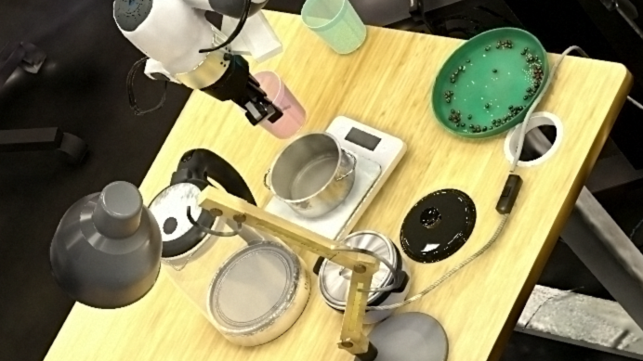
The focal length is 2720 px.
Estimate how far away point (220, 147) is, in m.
4.138
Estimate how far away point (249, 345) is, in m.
3.874
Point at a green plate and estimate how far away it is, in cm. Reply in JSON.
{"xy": [469, 87], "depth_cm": 393.8}
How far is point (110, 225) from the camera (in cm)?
341.4
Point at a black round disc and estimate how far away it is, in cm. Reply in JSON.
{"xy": [428, 241], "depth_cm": 379.8}
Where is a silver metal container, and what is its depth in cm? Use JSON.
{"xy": [295, 170], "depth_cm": 397.2}
